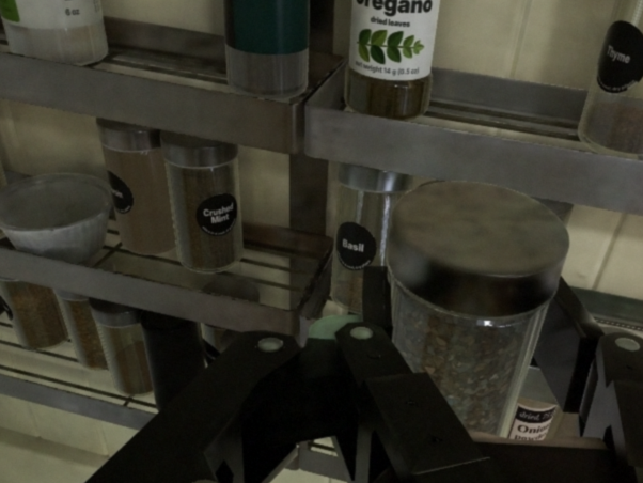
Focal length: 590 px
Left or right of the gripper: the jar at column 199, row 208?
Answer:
left
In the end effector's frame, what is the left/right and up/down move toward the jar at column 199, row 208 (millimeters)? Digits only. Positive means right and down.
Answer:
(-127, 32)
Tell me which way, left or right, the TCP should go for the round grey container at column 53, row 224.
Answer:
left
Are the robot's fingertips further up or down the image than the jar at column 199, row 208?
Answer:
down
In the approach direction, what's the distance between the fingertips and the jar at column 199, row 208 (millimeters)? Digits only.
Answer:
189
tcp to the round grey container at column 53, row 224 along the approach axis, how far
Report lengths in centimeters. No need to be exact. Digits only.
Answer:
24
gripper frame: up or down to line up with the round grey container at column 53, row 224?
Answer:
down
